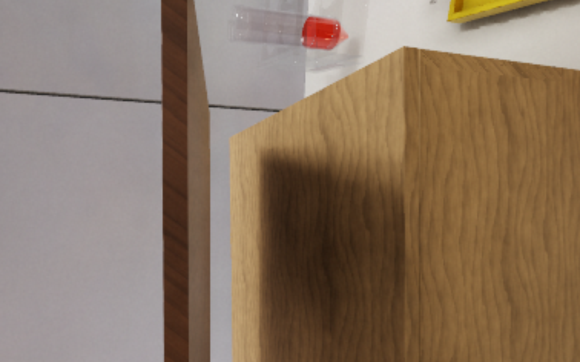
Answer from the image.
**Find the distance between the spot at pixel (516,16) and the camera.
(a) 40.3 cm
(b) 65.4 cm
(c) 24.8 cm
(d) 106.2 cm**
(c)

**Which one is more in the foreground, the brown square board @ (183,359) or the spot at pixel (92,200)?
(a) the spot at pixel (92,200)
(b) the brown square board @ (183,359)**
(b)

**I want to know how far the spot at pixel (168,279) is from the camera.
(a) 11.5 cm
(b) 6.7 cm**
(b)

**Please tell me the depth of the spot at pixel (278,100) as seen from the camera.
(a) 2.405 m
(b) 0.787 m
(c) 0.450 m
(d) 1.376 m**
(c)

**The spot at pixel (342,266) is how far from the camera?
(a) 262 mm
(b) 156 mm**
(b)

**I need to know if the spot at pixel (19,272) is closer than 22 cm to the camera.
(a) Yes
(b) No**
(b)

